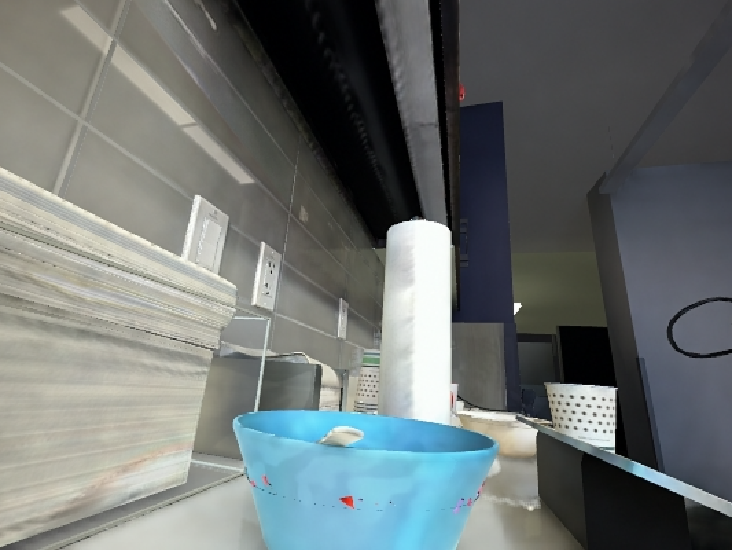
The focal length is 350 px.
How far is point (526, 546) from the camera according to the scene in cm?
24.0

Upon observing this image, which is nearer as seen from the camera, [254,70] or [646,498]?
[646,498]

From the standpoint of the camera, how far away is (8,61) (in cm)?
25.8

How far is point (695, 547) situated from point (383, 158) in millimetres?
806

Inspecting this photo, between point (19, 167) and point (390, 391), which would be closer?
point (19, 167)

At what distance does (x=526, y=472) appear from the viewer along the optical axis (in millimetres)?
464

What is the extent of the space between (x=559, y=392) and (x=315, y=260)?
55.3 centimetres

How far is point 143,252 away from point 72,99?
0.633 feet

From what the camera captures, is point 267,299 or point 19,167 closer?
point 19,167

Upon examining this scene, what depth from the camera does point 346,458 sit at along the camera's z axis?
162mm

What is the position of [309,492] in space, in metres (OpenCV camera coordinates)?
(-0.028, 0.105, 0.169)

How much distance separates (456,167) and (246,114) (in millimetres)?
502

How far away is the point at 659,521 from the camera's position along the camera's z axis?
23.2cm

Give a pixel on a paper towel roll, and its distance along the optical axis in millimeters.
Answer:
[415, 305], 473 millimeters

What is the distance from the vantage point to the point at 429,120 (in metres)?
0.700

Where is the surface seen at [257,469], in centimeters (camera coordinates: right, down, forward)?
(-5.9, 10.5, 18.7)

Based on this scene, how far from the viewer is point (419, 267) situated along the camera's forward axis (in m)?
0.488

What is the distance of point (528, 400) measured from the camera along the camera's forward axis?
70.65 inches
